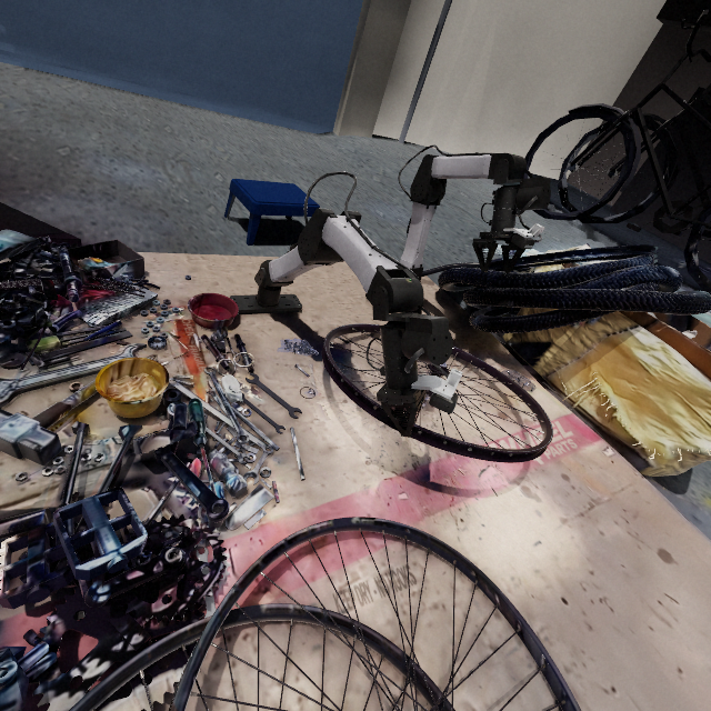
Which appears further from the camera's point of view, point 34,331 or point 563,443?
point 563,443

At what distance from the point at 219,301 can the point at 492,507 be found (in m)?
0.846

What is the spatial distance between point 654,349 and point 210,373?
3.713 feet

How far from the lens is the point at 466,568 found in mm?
668

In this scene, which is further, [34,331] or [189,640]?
[34,331]

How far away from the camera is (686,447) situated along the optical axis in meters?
0.957

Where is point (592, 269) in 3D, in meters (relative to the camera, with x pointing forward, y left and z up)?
(1.094, -0.685, 0.249)

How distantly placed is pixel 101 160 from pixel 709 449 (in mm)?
2234

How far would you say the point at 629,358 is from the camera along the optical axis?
1057 mm

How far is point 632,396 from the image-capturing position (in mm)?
1062

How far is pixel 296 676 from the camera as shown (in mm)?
510

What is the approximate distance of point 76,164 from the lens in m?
1.440

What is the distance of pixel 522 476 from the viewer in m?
0.907

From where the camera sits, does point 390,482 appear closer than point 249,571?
No

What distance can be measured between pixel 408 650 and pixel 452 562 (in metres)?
0.160

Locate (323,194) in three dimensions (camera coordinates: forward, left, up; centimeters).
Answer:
(204.2, 17.1, 86.6)

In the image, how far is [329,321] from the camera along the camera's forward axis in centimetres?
114.7

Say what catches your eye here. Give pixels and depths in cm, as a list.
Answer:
- bicycle wheel (484, 454): 70.0 cm
- blue stool (250, 196): 132.7 cm
- silver spanner (7, 384): 68.2 cm
